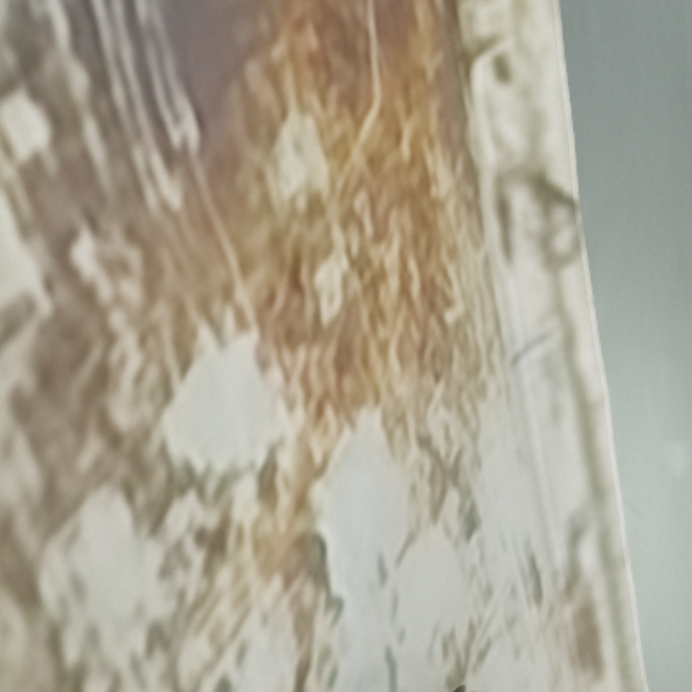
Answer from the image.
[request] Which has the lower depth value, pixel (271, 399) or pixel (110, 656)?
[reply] pixel (110, 656)
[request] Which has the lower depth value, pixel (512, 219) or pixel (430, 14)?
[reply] pixel (430, 14)
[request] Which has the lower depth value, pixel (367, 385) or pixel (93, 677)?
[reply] pixel (93, 677)
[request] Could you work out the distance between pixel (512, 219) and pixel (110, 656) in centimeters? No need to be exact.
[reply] 15cm
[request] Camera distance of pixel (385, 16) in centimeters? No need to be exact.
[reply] 24cm
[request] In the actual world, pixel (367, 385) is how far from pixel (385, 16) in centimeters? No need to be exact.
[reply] 7cm
